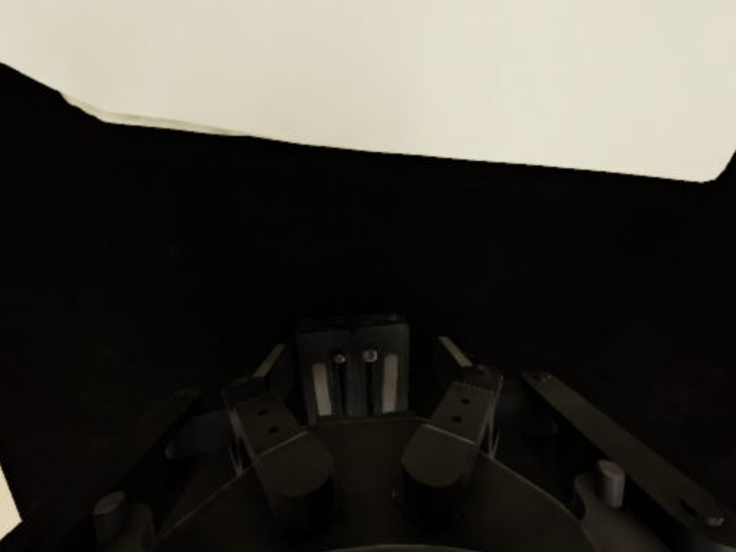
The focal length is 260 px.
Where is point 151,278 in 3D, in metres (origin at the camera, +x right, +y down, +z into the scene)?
(-0.110, 0.001, 0.135)

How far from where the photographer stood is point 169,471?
0.283ft

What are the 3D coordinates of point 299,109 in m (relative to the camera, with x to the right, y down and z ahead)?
(-0.028, -0.068, 0.107)

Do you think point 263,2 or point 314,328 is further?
point 314,328

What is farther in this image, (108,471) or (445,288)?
(445,288)

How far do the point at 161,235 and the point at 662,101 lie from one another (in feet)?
0.78

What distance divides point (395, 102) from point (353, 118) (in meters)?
0.02

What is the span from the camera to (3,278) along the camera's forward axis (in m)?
0.13

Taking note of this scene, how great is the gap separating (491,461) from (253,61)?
151 mm

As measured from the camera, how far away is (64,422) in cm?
16.5

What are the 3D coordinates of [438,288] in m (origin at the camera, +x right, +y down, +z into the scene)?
(0.040, 0.007, 0.148)

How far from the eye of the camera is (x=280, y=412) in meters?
0.07

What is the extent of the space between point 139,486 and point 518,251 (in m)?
0.17

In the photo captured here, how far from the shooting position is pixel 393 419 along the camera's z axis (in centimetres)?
7.9

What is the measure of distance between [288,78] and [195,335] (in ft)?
0.45

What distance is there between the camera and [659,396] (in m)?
0.19

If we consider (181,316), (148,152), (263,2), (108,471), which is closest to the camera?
(108,471)

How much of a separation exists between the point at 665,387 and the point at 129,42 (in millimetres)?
358

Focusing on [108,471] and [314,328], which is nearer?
[108,471]

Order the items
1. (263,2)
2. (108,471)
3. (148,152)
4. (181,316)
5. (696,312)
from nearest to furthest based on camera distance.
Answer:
(108,471) → (263,2) → (148,152) → (181,316) → (696,312)

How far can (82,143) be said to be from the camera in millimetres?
112

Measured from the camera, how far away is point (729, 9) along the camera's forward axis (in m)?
0.10

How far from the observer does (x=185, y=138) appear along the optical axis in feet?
0.37
